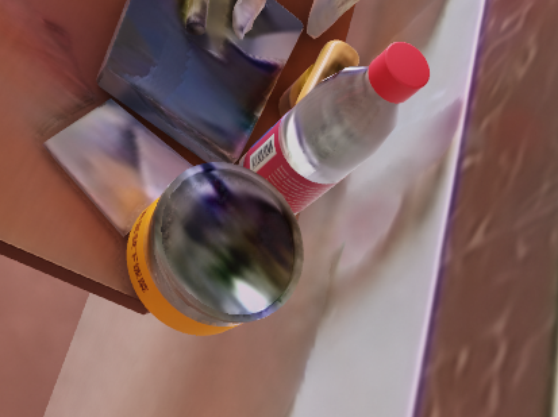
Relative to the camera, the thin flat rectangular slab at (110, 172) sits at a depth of 0.61 meters.
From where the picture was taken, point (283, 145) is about 0.60 meters away.
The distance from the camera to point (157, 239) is 0.55 meters.
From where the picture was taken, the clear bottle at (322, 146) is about 0.57 meters away.
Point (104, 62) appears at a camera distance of 0.63 meters.
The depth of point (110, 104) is 0.63 meters.
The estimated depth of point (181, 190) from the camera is 0.57 meters.
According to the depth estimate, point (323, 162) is 0.58 meters from the camera.
